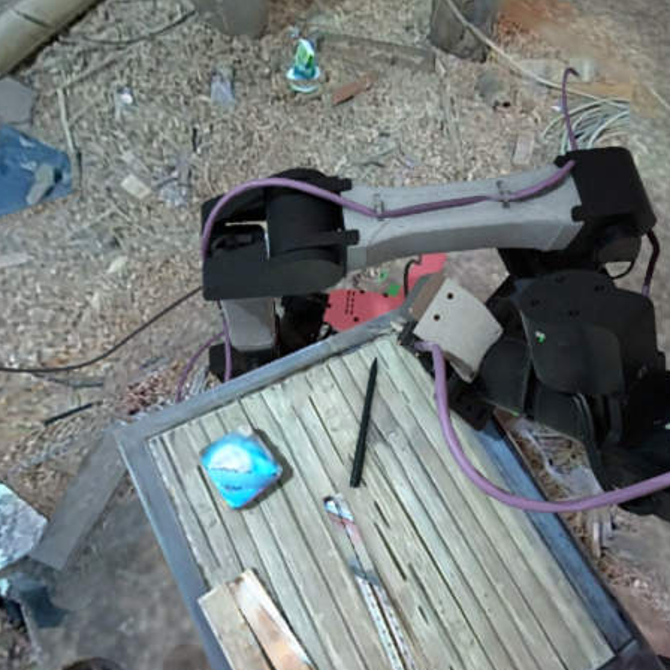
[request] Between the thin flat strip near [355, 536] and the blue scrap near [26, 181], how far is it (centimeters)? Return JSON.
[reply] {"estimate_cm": 88.3}
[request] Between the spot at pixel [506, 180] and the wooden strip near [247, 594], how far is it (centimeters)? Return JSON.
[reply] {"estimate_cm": 41.5}
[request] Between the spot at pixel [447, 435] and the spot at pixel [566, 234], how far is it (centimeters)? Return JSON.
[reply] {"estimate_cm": 24.9}
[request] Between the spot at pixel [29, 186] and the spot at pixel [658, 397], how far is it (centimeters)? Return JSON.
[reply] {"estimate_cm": 102.7}
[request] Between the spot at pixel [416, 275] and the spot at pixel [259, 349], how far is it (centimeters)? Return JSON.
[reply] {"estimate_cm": 39.0}
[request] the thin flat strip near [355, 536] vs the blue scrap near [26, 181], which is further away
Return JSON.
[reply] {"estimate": "blue scrap"}
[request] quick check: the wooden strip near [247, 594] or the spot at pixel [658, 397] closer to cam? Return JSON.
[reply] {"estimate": "spot at pixel [658, 397]"}
